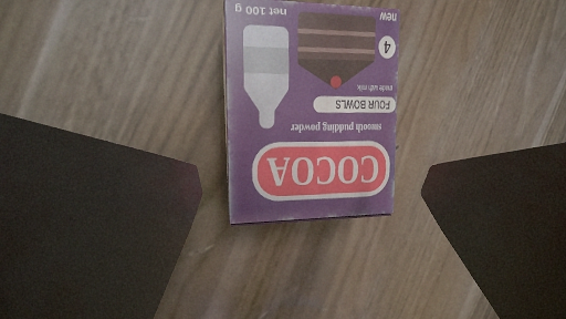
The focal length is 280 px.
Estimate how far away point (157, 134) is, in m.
0.13
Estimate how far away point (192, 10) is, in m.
0.13
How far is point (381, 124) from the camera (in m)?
0.12
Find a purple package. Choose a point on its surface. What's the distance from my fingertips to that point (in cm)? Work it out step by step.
Where the fingertips would meet: at (312, 178), depth: about 8.7 cm
Purple package: at (314, 74), depth: about 11.2 cm
Forward = object depth - fingertip depth = 11.2 - 8.7 = 2.5 cm
Right of the fingertips: about 0.3 cm
Down from the fingertips: about -4.0 cm
Straight-line distance = sqrt(forward^2 + right^2 + down^2) = sqrt(2.5^2 + 0.3^2 + (-4.0)^2) = 4.7 cm
